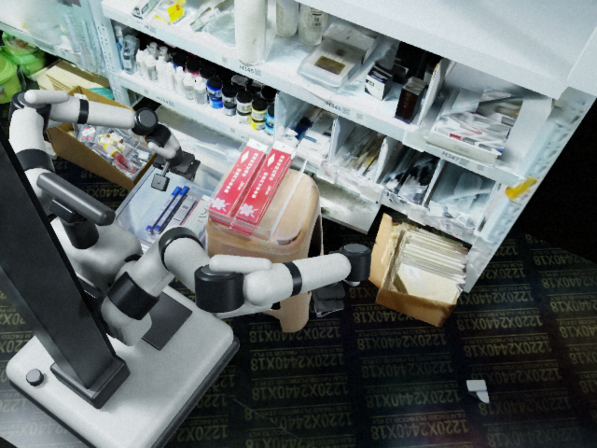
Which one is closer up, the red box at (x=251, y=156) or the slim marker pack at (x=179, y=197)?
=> That would be the red box.
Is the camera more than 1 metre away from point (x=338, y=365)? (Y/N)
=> Y
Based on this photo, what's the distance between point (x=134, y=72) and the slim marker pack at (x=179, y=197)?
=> Somewhere around 0.48 metres.
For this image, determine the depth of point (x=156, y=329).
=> Approximately 1.69 metres.
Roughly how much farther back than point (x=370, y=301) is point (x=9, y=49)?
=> It's 0.36 metres deeper.
